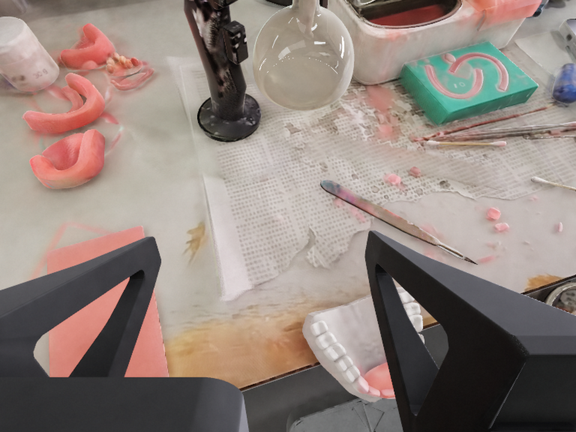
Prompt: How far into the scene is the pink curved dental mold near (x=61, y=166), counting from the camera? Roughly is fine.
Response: 26 cm

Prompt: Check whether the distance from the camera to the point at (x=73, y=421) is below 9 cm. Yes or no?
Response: yes

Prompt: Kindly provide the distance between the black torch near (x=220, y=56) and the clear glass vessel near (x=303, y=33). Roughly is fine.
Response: 8 cm

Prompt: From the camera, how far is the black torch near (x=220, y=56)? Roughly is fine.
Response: 22 cm

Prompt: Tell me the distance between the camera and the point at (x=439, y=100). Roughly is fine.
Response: 28 cm

